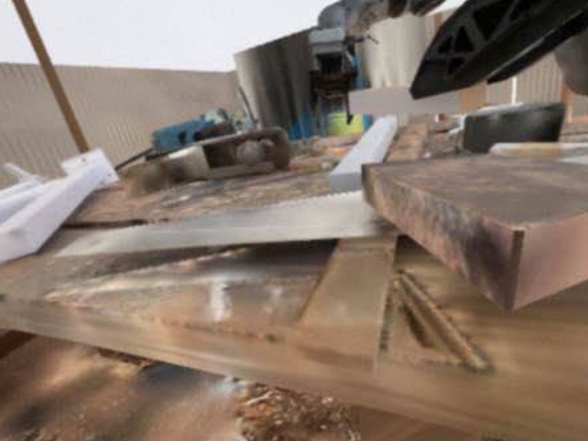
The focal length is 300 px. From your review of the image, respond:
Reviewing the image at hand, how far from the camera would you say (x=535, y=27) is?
0.097 meters

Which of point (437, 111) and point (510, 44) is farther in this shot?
point (437, 111)

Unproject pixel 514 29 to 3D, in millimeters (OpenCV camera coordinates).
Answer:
(75, -65, 99)

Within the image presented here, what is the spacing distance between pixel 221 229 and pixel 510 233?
156mm

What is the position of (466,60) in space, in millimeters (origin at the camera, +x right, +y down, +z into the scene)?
(67, -62, 113)

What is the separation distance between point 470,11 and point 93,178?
0.609 meters

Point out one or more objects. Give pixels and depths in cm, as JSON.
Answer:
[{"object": "hand saw", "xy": [250, 229], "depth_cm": 18.4}, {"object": "hand plane", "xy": [265, 150], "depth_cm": 43.6}, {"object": "dark brown wood block", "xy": [537, 245], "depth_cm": 7.3}, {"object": "white leg", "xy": [82, 179], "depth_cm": 49.1}]

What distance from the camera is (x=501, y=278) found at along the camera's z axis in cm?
7.7

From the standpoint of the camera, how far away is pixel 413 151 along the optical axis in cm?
31.7

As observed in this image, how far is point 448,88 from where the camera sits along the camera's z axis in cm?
12.7

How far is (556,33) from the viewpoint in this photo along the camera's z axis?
0.120 m

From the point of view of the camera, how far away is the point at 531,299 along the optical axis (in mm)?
78

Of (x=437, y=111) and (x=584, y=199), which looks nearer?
(x=584, y=199)

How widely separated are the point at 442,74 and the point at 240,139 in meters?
0.376

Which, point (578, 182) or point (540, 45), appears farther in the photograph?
point (540, 45)

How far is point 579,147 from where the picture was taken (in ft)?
0.723

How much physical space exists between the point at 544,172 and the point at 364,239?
0.083 m

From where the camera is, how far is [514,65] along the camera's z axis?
13.5 centimetres
